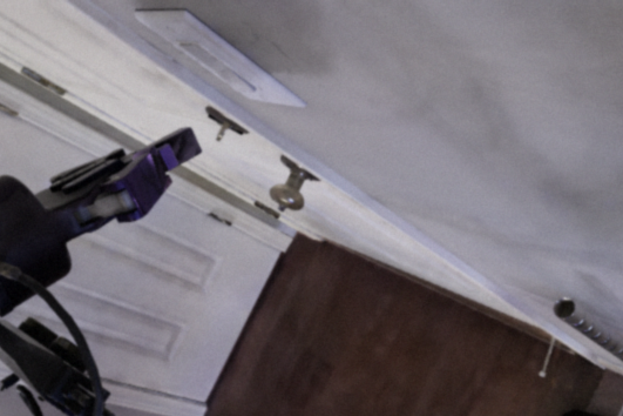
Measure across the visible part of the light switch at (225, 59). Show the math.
True size ~ 12.3 cm
Edges: (155, 9), (288, 105)
Size in the image = sqrt((288 - 155)**2 + (105 - 9)**2) = 164 px
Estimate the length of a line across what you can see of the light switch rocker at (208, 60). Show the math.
True size ~ 6.2 cm
Edges: (185, 43), (249, 91)
Size in the image = sqrt((249 - 185)**2 + (91 - 43)**2) = 80 px
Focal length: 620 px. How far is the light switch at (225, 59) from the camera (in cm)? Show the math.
Depth = focal length * true size / size in the image = 620 * 12.3 / 164 = 46.5 cm
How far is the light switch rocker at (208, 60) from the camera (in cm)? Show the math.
Depth = focal length * true size / size in the image = 620 * 6.2 / 80 = 48.0 cm
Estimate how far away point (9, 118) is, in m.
1.566
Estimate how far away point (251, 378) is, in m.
2.122
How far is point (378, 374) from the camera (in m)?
1.786
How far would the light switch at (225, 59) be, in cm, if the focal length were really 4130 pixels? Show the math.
Depth = focal length * true size / size in the image = 4130 * 12.3 / 164 = 309.8 cm
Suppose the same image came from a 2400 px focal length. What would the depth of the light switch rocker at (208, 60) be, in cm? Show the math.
Depth = focal length * true size / size in the image = 2400 * 6.2 / 80 = 186.0 cm
